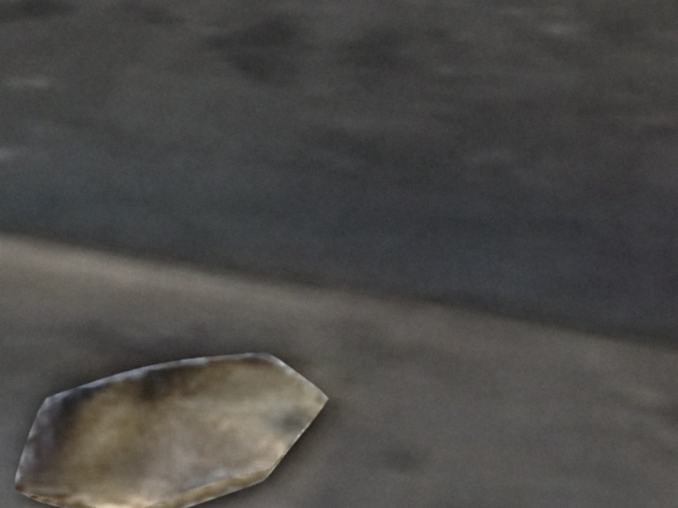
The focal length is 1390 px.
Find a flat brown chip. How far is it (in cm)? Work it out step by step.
Pixel: (152, 455)
Edge pixels: (15, 485), (316, 387)
Size in pixels = √((316 − 15)² + (485 − 387)²) = 317 px
Actual size ≈ 5.3 cm
Depth = focal length × actual size ÷ size in pixels = 1390 × 5.3 ÷ 317 = 23.2 cm
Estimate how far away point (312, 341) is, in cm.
24.8
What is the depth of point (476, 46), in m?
0.315
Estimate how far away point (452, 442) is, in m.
0.227
